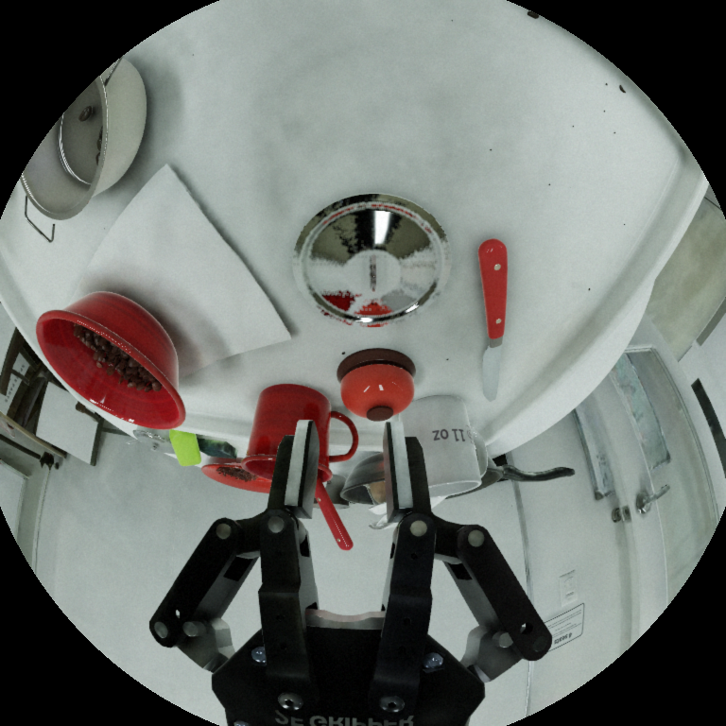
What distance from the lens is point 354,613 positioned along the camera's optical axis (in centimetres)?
52.3

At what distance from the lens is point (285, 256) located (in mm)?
149

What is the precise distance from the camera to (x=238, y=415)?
0.312 meters

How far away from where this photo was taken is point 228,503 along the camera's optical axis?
744 mm

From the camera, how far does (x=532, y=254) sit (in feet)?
0.475

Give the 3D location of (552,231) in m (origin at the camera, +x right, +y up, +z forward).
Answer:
(0.122, 0.085, 0.129)

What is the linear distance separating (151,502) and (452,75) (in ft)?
4.200

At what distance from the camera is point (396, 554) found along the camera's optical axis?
0.216ft

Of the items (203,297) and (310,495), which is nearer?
(310,495)

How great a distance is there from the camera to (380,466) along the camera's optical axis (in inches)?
15.15

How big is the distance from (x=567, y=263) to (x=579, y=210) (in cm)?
4.3

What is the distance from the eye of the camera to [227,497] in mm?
757

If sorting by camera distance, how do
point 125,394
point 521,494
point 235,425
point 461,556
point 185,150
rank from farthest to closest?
point 521,494 > point 235,425 > point 125,394 > point 185,150 > point 461,556

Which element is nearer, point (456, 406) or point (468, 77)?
point (468, 77)

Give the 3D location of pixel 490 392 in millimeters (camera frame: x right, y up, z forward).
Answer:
(141, -33, 275)

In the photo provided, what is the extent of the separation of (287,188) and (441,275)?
0.345 feet

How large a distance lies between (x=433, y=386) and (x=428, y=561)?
211mm

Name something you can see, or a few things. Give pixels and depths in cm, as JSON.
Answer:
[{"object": "red handled knife", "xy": [491, 280], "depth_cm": 15.1}, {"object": "red bowl", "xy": [113, 319], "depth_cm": 12.3}]
